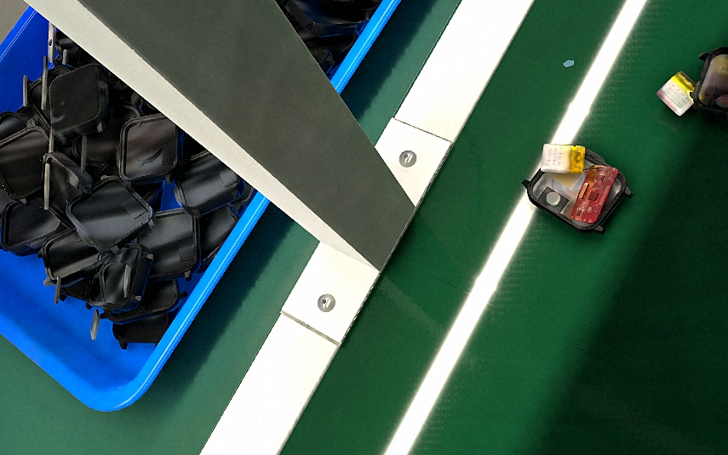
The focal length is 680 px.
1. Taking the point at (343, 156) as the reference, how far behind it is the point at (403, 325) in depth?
0.077 meters
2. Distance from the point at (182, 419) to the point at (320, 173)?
0.185 meters
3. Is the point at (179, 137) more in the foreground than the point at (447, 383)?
nope
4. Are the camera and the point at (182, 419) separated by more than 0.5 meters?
nope
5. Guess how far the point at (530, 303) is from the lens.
0.337 meters
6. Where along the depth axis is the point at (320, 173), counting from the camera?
0.266 meters
